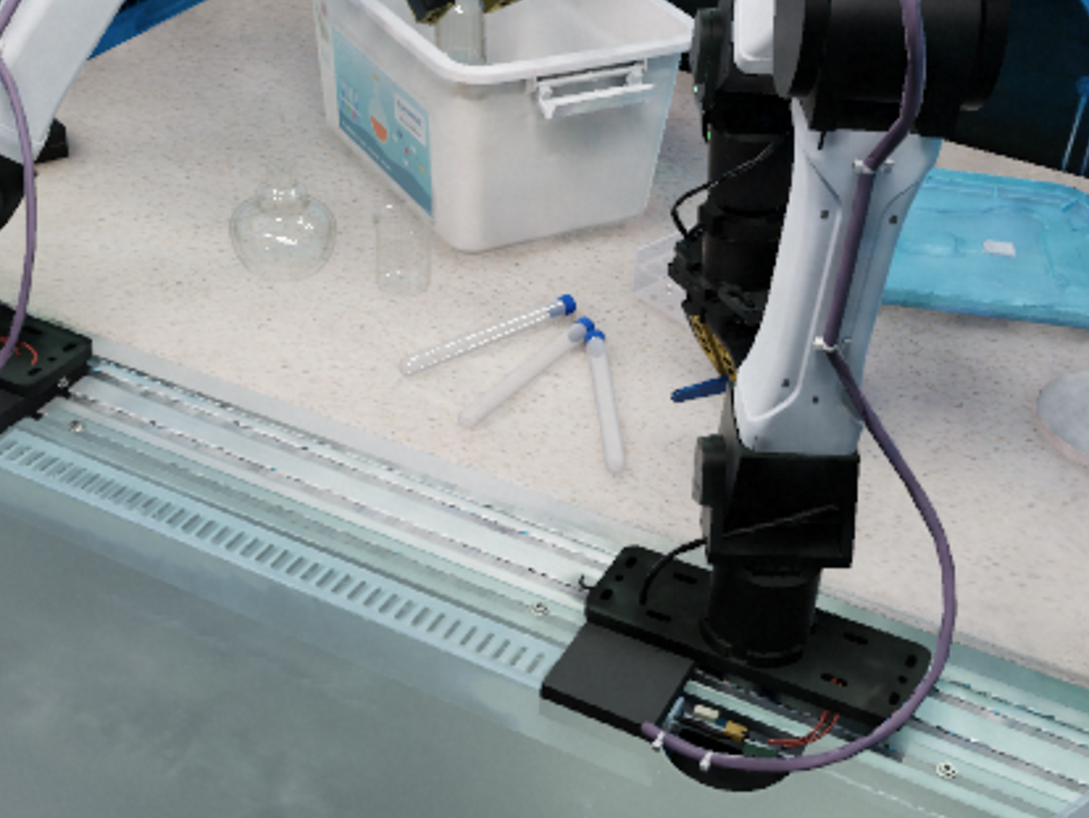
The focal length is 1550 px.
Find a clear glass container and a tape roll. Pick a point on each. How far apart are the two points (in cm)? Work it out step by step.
Clear glass container: pixel (282, 222), depth ≈ 118.6 cm
Tape roll: pixel (1066, 401), depth ≈ 116.8 cm
Gap in the image plane ≈ 61.0 cm
Depth gap = 118.6 − 116.8 = 1.8 cm
Distance = √(gap in the image plane² + depth gap²) = √(61.0² + 1.8²) = 61.0 cm
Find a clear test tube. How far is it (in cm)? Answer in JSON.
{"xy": [409, 366], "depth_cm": 112.0}
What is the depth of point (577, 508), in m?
1.034
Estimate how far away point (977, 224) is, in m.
1.389
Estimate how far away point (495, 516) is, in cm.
101.5
